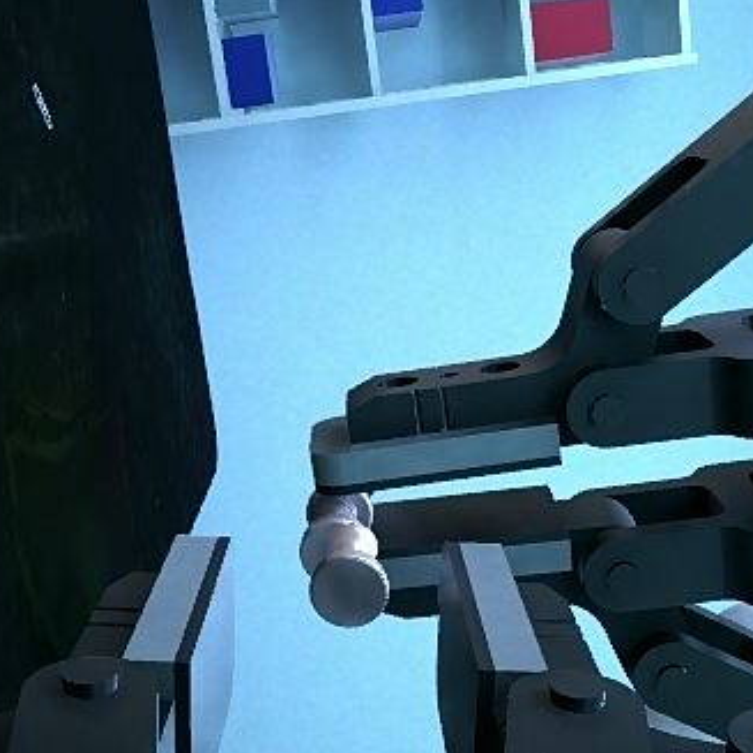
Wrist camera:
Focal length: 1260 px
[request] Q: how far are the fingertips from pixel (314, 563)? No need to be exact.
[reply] 0.03 m
